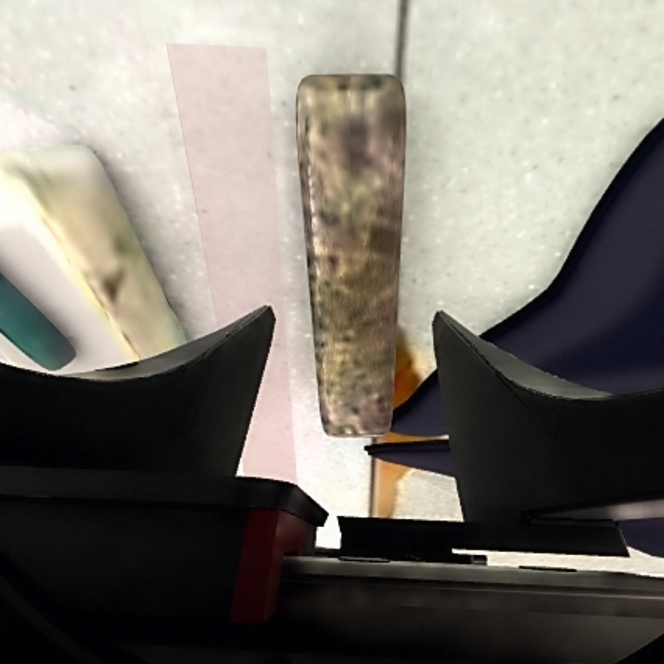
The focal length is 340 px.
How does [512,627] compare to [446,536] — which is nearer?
[512,627]

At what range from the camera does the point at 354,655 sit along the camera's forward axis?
33 millimetres

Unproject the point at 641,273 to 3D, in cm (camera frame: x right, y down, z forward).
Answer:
(19.3, -4.0, 18.5)

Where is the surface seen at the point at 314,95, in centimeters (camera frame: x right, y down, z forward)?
(-0.6, -10.3, 13.3)

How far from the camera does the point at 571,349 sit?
22.1 centimetres

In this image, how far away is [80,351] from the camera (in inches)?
8.68

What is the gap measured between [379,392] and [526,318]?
110 millimetres

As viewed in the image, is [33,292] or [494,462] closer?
[494,462]

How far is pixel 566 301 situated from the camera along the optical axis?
0.202 m

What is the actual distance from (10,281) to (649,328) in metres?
0.384

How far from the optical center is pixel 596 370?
22.8 cm

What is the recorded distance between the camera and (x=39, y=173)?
0.165m

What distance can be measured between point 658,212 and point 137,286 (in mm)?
310

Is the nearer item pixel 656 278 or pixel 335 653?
pixel 335 653

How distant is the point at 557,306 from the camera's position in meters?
0.204

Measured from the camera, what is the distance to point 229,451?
124 millimetres

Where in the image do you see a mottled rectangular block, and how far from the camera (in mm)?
(337, 111), 134 mm

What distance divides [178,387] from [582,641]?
83 millimetres
